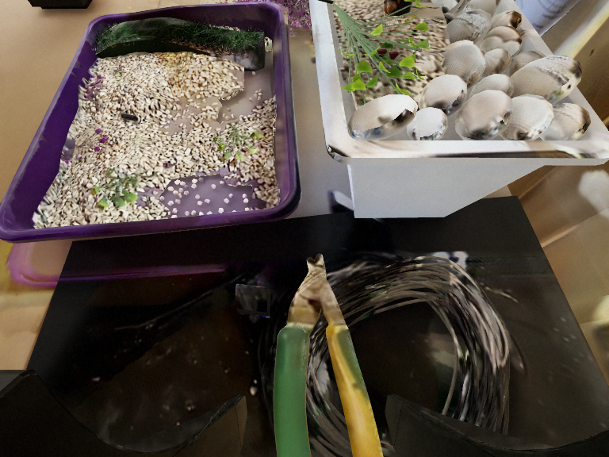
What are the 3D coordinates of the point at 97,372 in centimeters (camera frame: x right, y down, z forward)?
(-14.0, 9.7, 19.6)

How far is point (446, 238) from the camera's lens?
24.3 cm

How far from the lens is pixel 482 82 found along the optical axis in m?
0.158

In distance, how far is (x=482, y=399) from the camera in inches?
6.99

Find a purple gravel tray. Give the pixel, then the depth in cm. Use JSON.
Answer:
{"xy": [270, 21], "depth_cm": 36.0}

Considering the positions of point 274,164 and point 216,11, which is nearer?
point 274,164

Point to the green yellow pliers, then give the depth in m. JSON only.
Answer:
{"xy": [296, 336], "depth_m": 0.173}

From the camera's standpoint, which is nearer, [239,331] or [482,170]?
[482,170]

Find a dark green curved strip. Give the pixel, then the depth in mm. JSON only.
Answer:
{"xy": [171, 29], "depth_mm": 329}

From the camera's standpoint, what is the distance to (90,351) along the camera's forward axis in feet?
0.663

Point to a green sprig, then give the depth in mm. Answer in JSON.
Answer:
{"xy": [363, 67], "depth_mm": 161}

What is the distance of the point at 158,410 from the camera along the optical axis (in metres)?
0.185

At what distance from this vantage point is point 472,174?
6.90 inches

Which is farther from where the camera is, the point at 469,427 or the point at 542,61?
the point at 542,61

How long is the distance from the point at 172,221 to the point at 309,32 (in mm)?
325

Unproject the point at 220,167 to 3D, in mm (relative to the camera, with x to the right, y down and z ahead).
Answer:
(-80, -58, 276)

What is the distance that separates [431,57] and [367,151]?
90 millimetres

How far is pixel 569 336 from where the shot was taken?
0.675 ft

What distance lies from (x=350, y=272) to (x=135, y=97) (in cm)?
28.5

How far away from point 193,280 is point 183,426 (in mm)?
157

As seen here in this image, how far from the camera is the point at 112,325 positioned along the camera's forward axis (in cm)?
21.1
